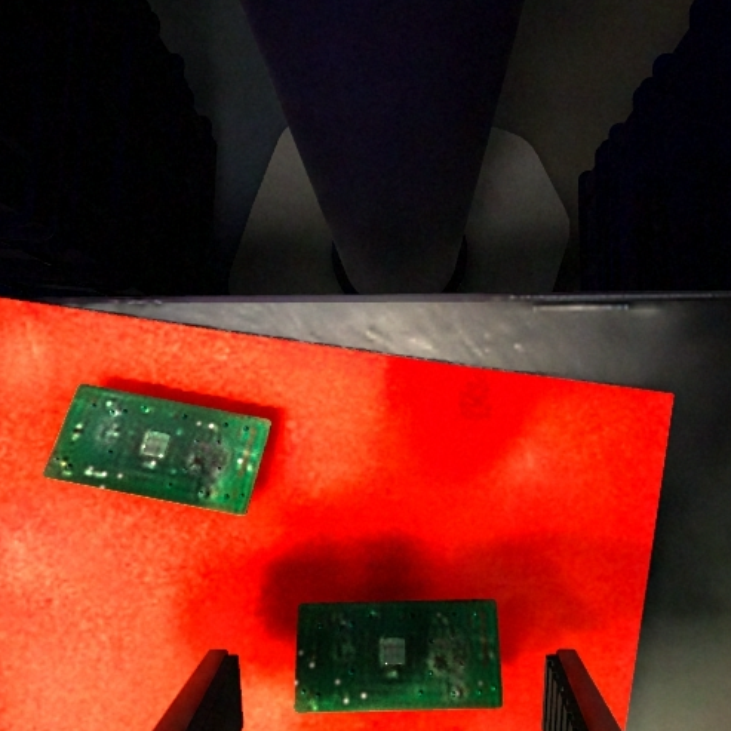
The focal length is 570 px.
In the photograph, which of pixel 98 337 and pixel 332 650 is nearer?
pixel 332 650

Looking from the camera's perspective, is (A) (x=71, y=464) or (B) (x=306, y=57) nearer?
(A) (x=71, y=464)

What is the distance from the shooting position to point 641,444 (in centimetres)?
16.8

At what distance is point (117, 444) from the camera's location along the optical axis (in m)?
0.17

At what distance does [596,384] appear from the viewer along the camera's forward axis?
171 mm

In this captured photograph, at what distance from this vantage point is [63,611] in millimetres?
176

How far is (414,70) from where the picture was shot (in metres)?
0.33

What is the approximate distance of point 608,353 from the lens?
175mm

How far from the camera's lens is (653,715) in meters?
0.16

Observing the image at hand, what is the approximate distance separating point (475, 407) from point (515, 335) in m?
0.03

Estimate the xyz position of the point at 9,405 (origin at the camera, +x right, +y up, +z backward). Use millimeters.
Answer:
(-108, -13, -185)

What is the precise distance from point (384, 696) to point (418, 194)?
1.348 ft

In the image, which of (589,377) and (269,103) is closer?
(589,377)

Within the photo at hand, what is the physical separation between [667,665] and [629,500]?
5.3 cm

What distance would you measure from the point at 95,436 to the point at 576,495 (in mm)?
142

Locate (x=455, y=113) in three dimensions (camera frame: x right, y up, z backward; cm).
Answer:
(6.1, 16.3, -38.4)

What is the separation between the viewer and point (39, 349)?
0.612ft
